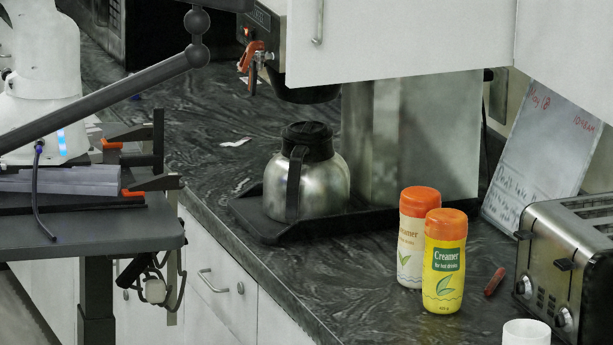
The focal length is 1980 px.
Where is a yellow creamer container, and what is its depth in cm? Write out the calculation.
Location: (439, 291)
Edge pixels: (422, 273), (464, 275)
Apparent size = √((464 − 422)² + (275 − 273)²) = 42 px
Physical size ≈ 7.2 cm
Distance from the camera = focal length × physical size / apparent size = 1980 × 7.2 / 42 = 339.4 cm
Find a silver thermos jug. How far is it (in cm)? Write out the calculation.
Location: (310, 174)
Edge pixels: (263, 177), (349, 174)
Apparent size = √((349 − 263)² + (177 − 174)²) = 86 px
Physical size ≈ 16.3 cm
Distance from the camera = focal length × physical size / apparent size = 1980 × 16.3 / 86 = 375.3 cm
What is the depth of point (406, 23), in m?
3.151
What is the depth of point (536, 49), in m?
3.172
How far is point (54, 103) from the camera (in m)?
3.370
